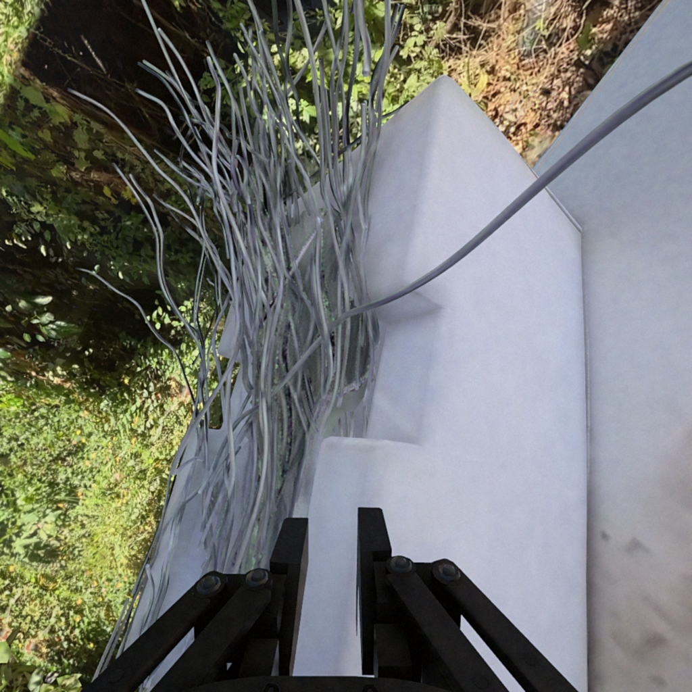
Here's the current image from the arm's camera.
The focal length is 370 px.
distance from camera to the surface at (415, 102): 24.8 cm.
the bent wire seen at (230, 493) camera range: 22.6 cm.
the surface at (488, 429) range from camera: 20.7 cm.
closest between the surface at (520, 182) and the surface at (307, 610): The surface at (307, 610).
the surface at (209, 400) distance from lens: 17.9 cm.
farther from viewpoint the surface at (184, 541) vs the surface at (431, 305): The surface at (184, 541).
